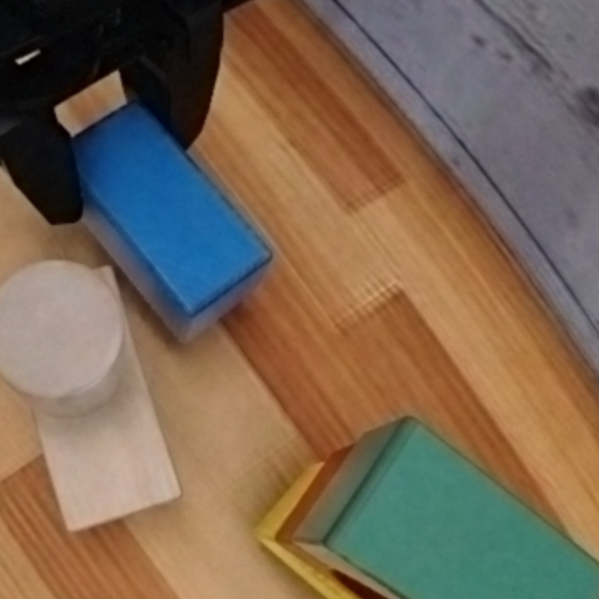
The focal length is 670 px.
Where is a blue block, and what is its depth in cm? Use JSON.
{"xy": [146, 210], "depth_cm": 16.7}
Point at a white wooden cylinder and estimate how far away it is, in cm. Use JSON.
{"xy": [65, 334], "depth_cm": 12.7}
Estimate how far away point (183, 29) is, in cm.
14.4
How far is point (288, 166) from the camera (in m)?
0.229
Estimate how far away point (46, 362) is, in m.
0.125
